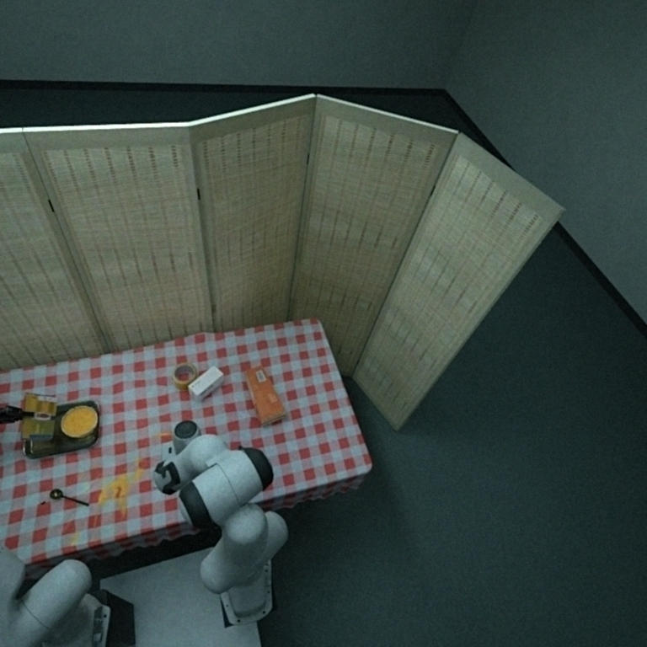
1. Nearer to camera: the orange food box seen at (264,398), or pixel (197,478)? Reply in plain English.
Should be pixel (197,478).
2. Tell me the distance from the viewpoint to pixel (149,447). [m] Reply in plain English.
Its depth is about 1.68 metres.
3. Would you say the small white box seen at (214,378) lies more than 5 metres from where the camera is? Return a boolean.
False
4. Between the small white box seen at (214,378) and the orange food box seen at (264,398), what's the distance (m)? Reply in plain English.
That's roughly 0.22 metres.
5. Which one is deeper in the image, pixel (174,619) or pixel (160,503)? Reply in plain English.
That would be pixel (174,619).
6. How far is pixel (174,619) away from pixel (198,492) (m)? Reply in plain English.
About 1.29 metres apart.
